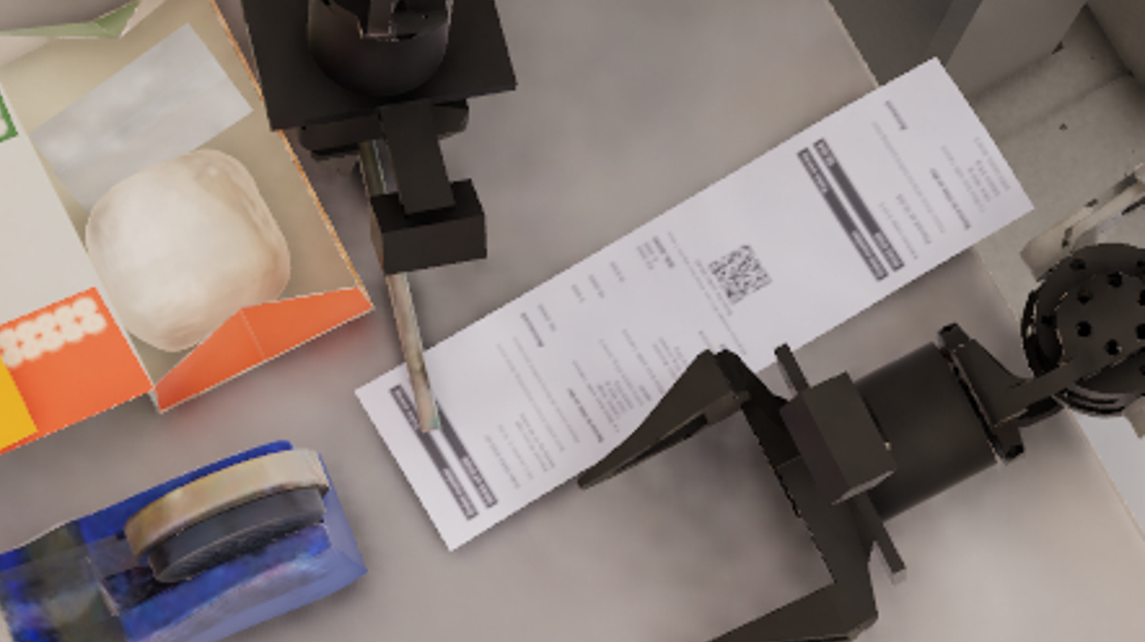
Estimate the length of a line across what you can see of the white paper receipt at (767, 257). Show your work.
Actual size ≈ 29.8 cm
Endpoints: (402, 471), (986, 130)
Size in the image = √((986 − 402)² + (471 − 130)²) = 676 px
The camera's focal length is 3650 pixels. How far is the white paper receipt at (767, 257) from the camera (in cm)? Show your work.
Distance from the camera = focal length × actual size ÷ size in the image = 3650 × 29.8 ÷ 676 = 160.9 cm
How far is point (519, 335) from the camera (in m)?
1.568
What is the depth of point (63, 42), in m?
1.592
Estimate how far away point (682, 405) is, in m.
1.467
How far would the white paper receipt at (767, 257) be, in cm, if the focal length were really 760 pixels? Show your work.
Distance from the camera = focal length × actual size ÷ size in the image = 760 × 29.8 ÷ 676 = 33.5 cm
